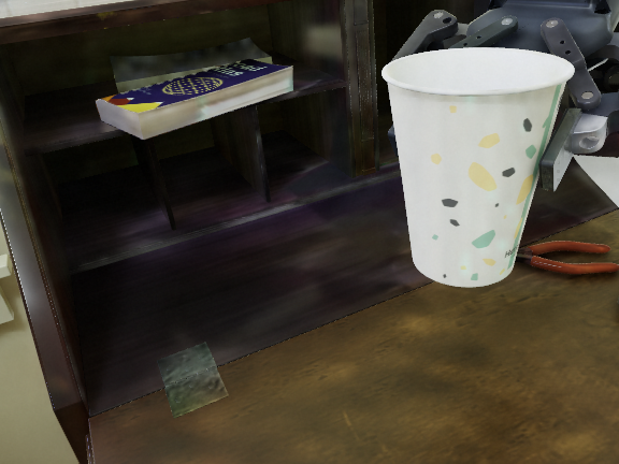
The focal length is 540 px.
How far is the book near x=200, y=91 to pixel x=167, y=17?
Options: 0.043 m | 0.076 m
0.076 m
how far away is the book near x=200, y=91 from the camera in this shot
Options: 1.029 m | 0.561 m
0.561 m
The paper cup near x=443, y=112 and pixel x=517, y=336: which is further from the camera?
Options: pixel x=517, y=336 | the paper cup near x=443, y=112
pixel x=517, y=336
How far from the red pliers near x=559, y=245 is pixel x=514, y=244?
Options: 0.438 m | 0.179 m | 0.280 m | 0.114 m
0.280 m
